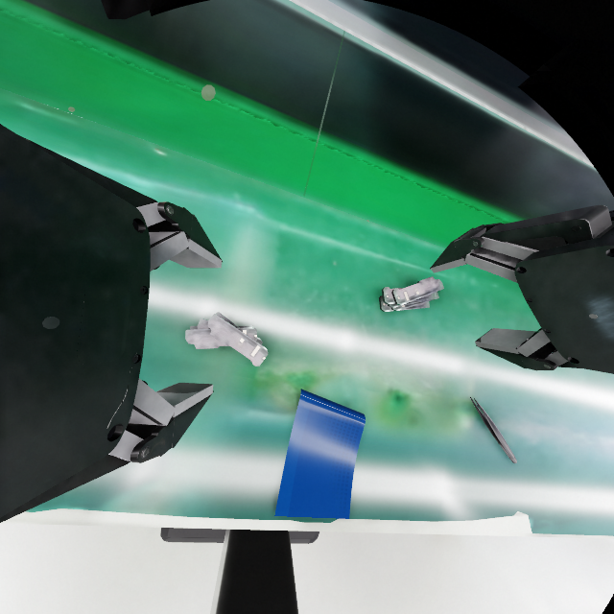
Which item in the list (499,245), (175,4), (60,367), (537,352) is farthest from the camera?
(537,352)

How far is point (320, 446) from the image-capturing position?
0.748 ft

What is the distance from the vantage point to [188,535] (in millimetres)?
636

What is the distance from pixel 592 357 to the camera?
0.371 ft

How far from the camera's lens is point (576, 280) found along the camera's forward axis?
0.332ft

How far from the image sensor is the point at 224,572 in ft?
1.247

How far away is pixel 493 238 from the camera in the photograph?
0.140 meters

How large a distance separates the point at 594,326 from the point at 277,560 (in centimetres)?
66.1

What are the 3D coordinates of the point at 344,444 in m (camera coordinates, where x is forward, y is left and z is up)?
(0.233, -0.046, -0.169)

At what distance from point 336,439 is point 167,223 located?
10.56 inches

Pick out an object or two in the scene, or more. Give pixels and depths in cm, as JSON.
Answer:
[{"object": "metal brackets", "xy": [410, 294], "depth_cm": 24.8}, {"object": "blue sheet", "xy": [327, 475], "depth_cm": 22.6}, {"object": "tweezers", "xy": [503, 441], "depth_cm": 27.7}]

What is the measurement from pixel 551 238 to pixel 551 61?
17.5 centimetres

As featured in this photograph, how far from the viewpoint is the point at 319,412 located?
0.226 meters

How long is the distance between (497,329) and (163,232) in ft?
0.989

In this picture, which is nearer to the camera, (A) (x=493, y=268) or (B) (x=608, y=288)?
(B) (x=608, y=288)

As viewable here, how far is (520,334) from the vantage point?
0.177m

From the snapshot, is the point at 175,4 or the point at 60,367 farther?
the point at 60,367

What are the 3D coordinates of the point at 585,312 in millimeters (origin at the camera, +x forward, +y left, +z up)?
(105, -154, -3)
